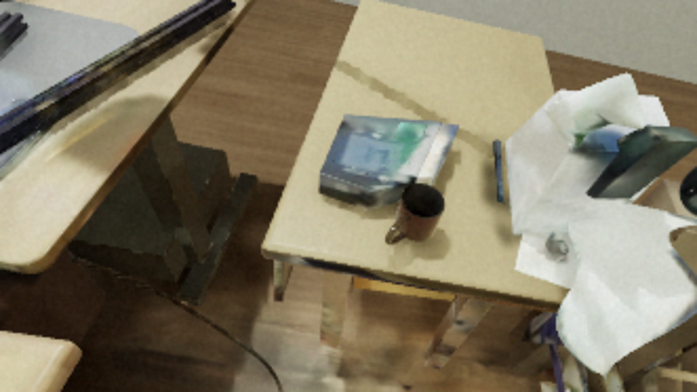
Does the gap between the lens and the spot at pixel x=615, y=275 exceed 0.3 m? Yep
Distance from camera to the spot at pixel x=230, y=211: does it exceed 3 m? Nope
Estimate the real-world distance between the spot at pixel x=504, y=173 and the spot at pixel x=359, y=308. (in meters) About 0.762 m
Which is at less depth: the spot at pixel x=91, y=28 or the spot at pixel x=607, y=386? The spot at pixel x=91, y=28
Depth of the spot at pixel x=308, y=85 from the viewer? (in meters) About 2.014 m
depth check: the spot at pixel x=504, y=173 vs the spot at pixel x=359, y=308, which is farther The spot at pixel x=359, y=308
